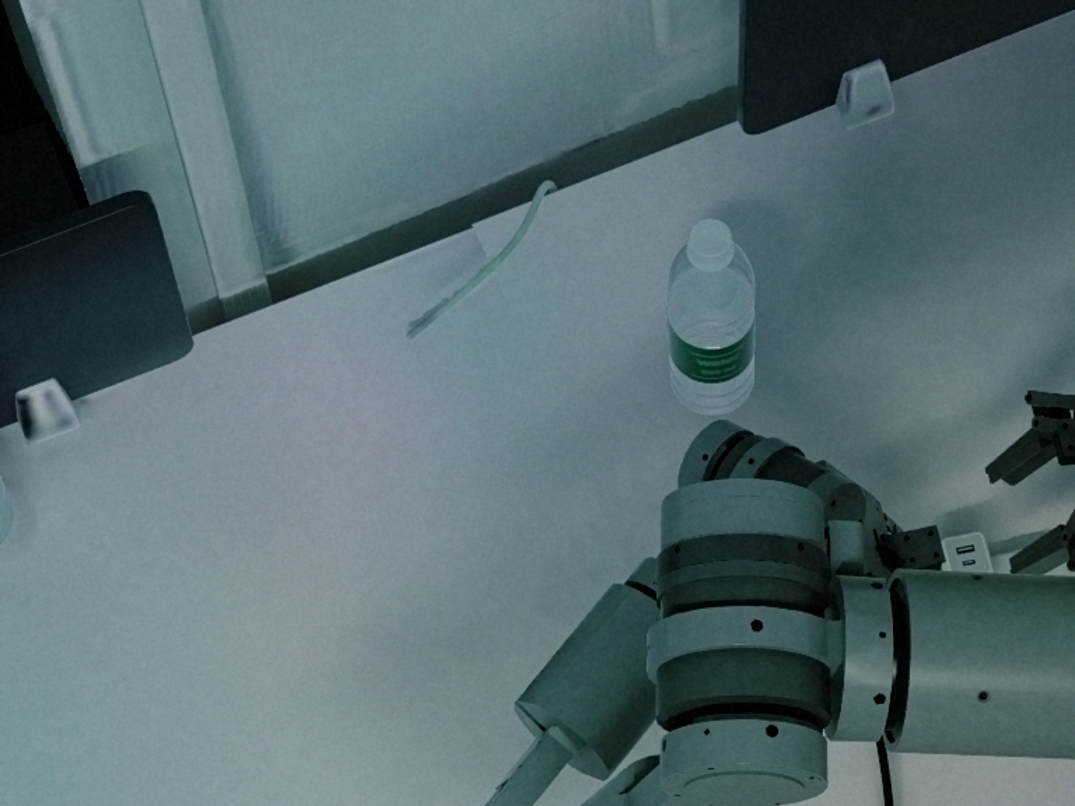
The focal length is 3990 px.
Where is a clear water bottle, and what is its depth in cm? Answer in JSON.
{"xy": [704, 360], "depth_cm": 277.3}
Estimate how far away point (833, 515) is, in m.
2.384
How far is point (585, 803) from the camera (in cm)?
215.3
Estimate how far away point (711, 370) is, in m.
2.786
